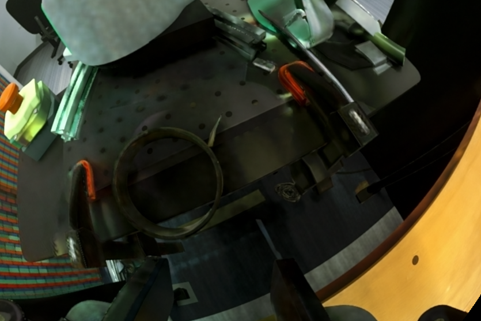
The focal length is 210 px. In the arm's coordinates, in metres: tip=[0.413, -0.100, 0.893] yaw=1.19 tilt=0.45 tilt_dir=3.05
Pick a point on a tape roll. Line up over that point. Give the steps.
Tape roll: at (121, 191)
Spot straight below the gripper: (253, 233)
Gap right in the image ≈ -0.090 m
Gap up in the image ≈ 0.042 m
Image right, in the arm's axes = (cos(yaw), sin(yaw)) = (cos(1.19), sin(1.19)) = (0.372, 0.928)
Image up, in the arm's axes = (-sin(yaw), cos(yaw)) = (-0.928, 0.372)
Move = gap right × image right + gap up × image up = -0.090 × (0.372, 0.928) + 0.042 × (-0.928, 0.372) = (-0.072, -0.068) m
Goal = tip + move = (0.413, -0.100) + (-0.072, -0.068) = (0.341, -0.168) m
Distance to move = √((-0.072)² + (-0.068)²) = 0.099 m
Lined up before the move (within 0.02 m)? 0.099 ≥ 0.02, so no
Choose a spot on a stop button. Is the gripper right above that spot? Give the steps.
Stop button: at (42, 105)
Spot straight below the gripper: (253, 233)
Gap right in the image ≈ -0.238 m
Gap up in the image ≈ 0.133 m
Image right, in the arm's axes = (cos(yaw), sin(yaw)) = (cos(1.19), sin(1.19)) = (0.372, 0.928)
Image up, in the arm's axes = (-sin(yaw), cos(yaw)) = (-0.928, 0.372)
Move = gap right × image right + gap up × image up = -0.238 × (0.372, 0.928) + 0.133 × (-0.928, 0.372) = (-0.212, -0.171) m
Goal = tip + move = (0.413, -0.100) + (-0.212, -0.171) = (0.201, -0.271) m
Distance to move = √((-0.212)² + (-0.171)²) = 0.272 m
Lined up (within 0.02 m)? 0.272 ≥ 0.02, so no
